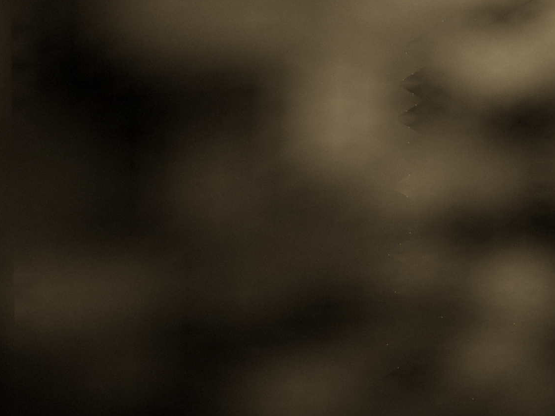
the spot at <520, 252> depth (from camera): 2.9 m.
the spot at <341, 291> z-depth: 2.8 m.
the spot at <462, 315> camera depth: 2.9 m.
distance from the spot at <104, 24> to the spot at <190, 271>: 0.3 m.
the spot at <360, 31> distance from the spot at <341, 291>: 0.3 m.
